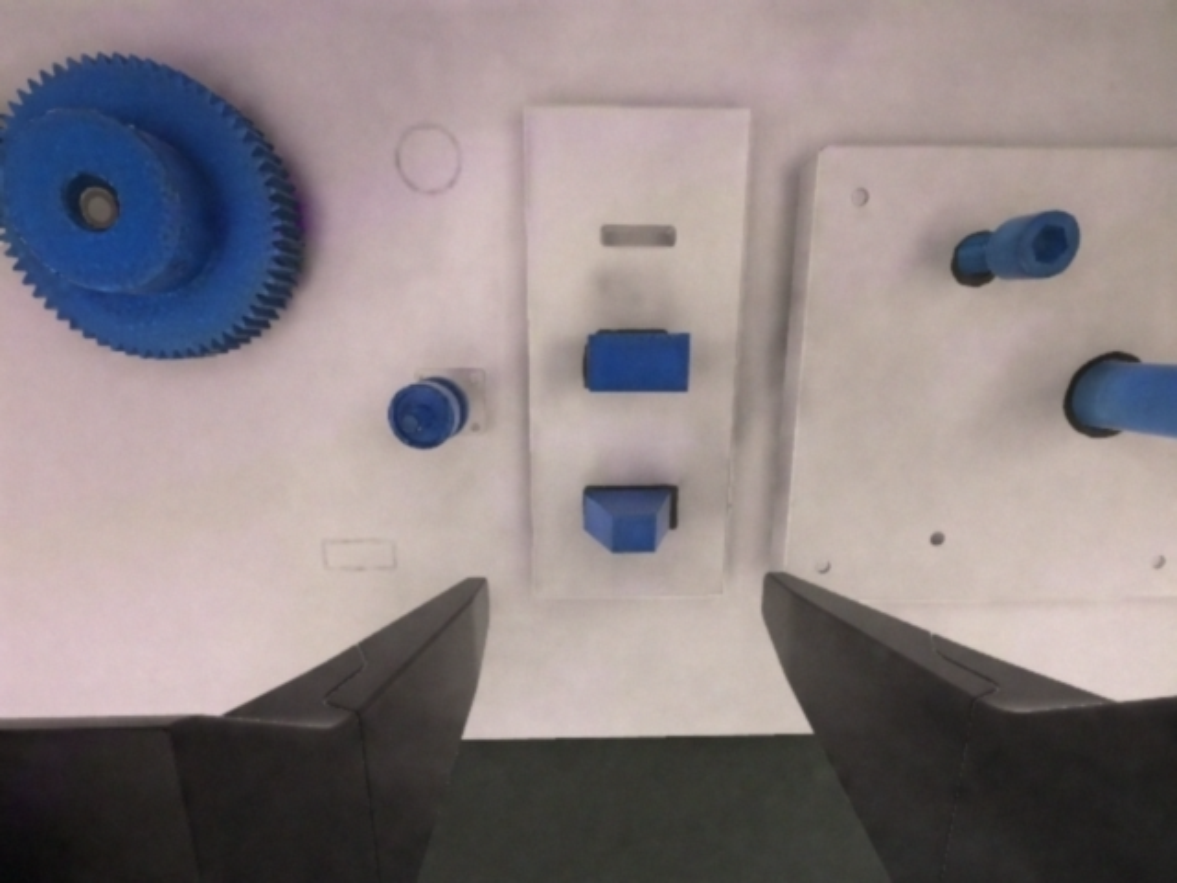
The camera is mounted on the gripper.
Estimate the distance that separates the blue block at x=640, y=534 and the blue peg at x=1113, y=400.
Looks like 4.5 in.

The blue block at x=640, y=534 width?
Probably around 0.8 in.

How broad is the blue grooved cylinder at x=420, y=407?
About 0.5 in.

